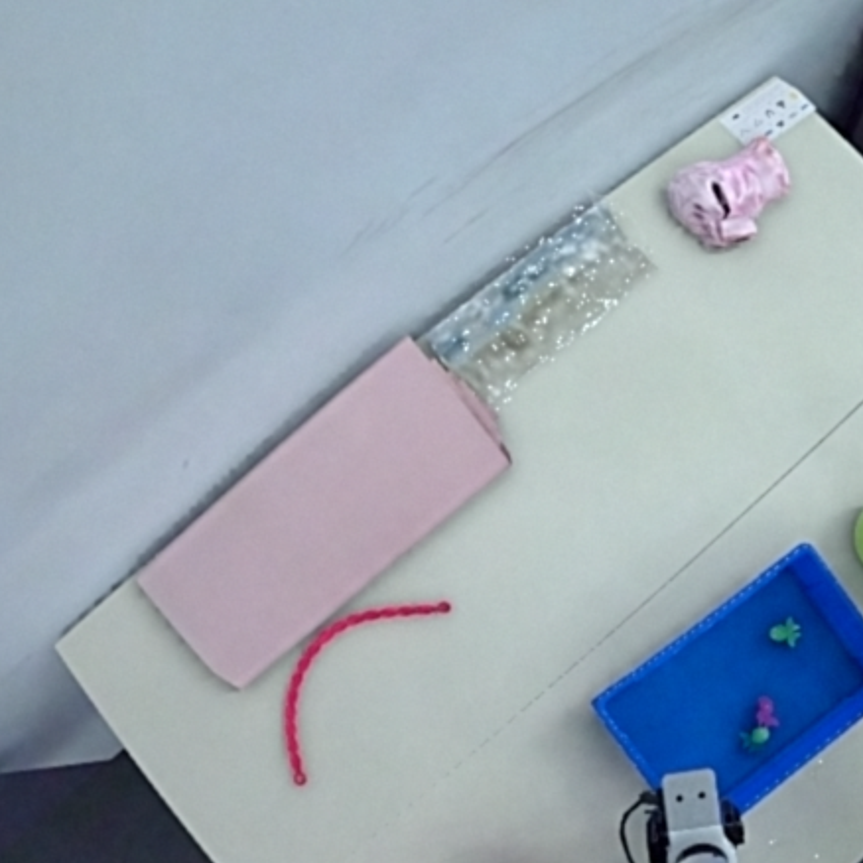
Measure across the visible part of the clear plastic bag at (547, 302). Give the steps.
Real size ~ 12.9 cm
Opposite edges: (508, 257), (579, 338)
Size in the image = sqrt((579 - 508)**2 + (338 - 257)**2) = 108 px
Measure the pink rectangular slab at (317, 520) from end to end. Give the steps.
Real size ~ 42.7 cm
Opposite edges: (183, 636), (470, 389)
Size in the image = sqrt((470 - 183)**2 + (636 - 389)**2) = 379 px
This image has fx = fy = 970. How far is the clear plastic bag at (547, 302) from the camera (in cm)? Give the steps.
Depth = focal length * real size / size in the image = 970 * 12.9 / 108 = 115.9 cm
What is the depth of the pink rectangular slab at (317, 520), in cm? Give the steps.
Depth = focal length * real size / size in the image = 970 * 42.7 / 379 = 109.3 cm
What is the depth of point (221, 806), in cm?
101.7
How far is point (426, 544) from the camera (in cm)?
109.2
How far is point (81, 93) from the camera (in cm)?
46.9
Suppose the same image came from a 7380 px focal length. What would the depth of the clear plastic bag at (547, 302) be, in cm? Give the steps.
Depth = focal length * real size / size in the image = 7380 * 12.9 / 108 = 881.5 cm
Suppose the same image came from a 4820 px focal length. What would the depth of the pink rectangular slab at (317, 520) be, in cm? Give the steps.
Depth = focal length * real size / size in the image = 4820 * 42.7 / 379 = 543.0 cm
